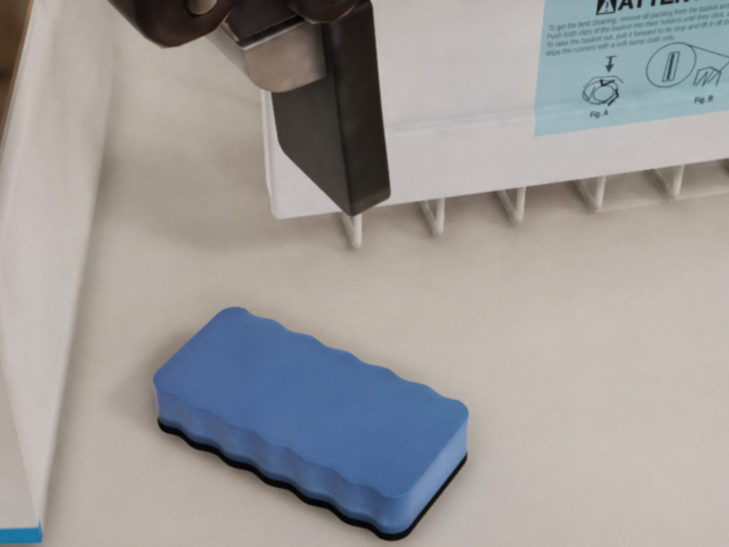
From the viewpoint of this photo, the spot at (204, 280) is 58 cm away.
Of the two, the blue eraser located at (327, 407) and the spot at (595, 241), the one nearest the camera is the blue eraser located at (327, 407).
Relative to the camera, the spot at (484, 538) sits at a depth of 48 cm.
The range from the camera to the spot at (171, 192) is 63 cm.
